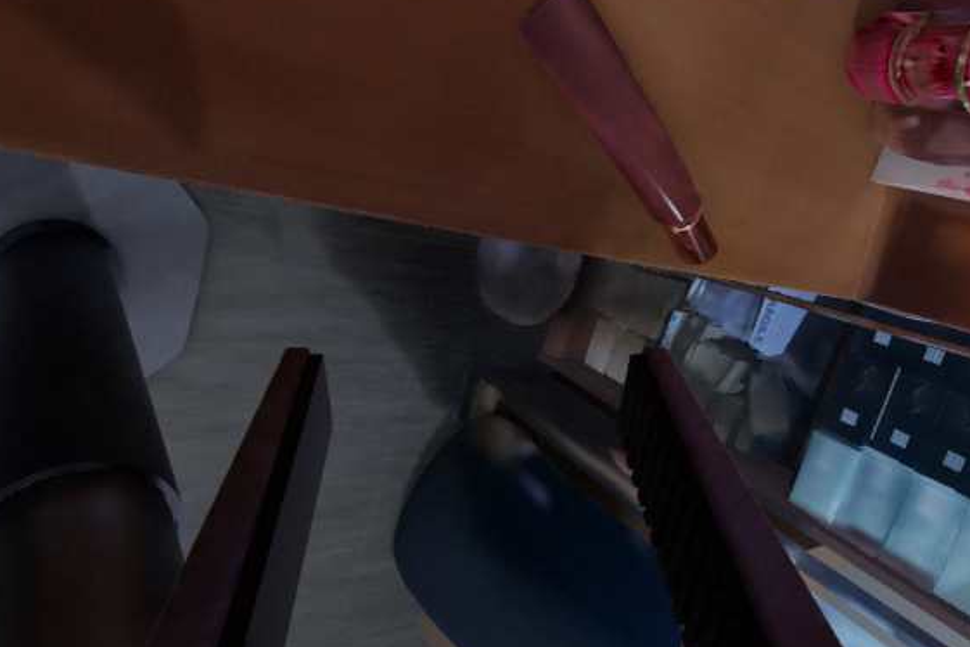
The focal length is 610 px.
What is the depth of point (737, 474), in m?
0.093
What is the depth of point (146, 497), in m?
0.498
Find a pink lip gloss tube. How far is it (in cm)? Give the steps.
Pixel: (583, 75)
Opposite edges: (585, 122), (643, 89)
Size in pixels = sqrt((643 - 585)**2 + (122 - 89)**2) = 67 px
Real size ~ 2.2 cm
Distance from the camera = focal length * real size / size in pixels = 610 * 2.2 / 67 = 20.0 cm
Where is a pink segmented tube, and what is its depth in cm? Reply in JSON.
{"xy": [927, 61], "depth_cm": 25.9}
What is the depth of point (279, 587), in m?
0.088
